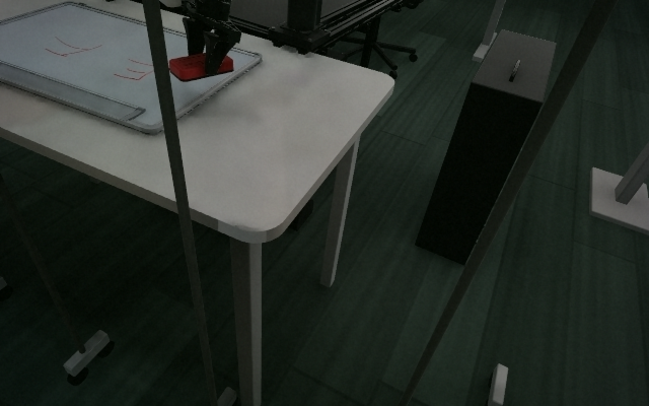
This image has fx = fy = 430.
Measure the spot at (86,228) to the case at (490,104), straight line. Give it in meters. -> 1.43 m.
Measure the red eraser at (196,63) to the spot at (485,238), straight line. Give it in meters. -> 0.58 m.
Measure the spot at (331,248) to the spot at (527,49), straight line. Give it in meters. -> 0.95 m.
Measure the spot at (515,181) to the spot at (312,391), straight line. Give it in meters. -> 0.95 m.
